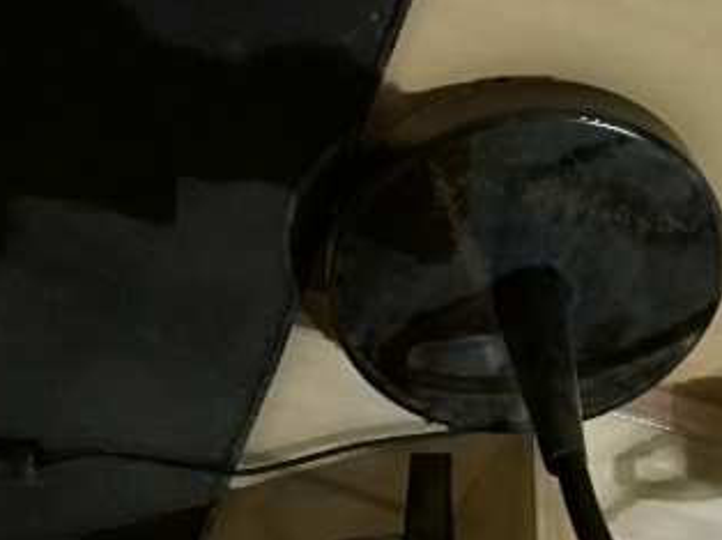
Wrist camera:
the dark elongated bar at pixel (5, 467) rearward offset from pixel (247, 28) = 116 mm.
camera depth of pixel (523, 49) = 252 mm.
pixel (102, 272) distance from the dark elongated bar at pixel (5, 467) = 117 mm.
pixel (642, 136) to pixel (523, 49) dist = 40 mm.
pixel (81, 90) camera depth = 270 mm.
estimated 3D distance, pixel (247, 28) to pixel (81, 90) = 53 mm.
